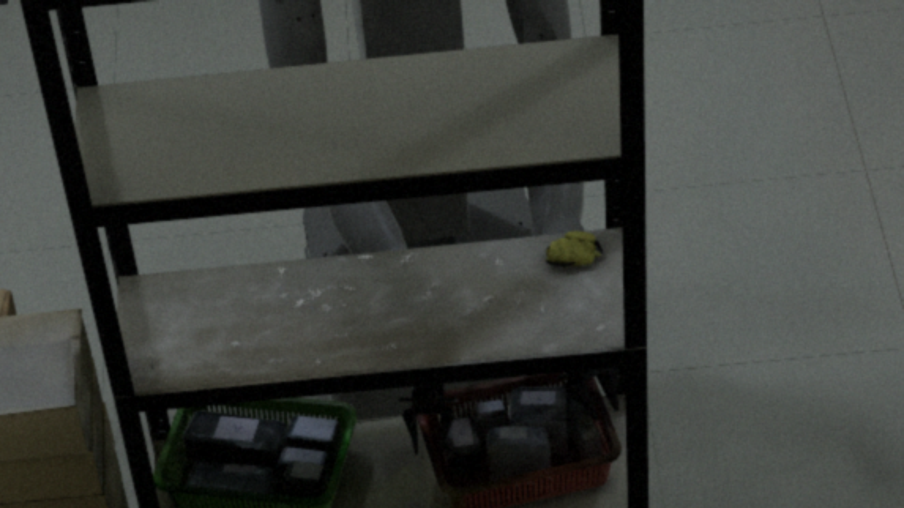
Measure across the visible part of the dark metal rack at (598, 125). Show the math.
True size: about 90.5 cm
Opposite edges: (107, 374), (646, 369)
Size in the image = sqrt((646 - 107)^2 + (374 - 369)^2) = 539 px
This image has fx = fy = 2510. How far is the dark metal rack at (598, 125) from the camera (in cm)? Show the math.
Depth = focal length * true size / size in the image = 2510 * 90.5 / 539 = 421.4 cm
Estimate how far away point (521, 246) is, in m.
4.381
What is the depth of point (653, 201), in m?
5.919
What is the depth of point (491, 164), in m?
3.891
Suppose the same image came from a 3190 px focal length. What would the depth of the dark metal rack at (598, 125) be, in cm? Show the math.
Depth = focal length * true size / size in the image = 3190 * 90.5 / 539 = 535.6 cm
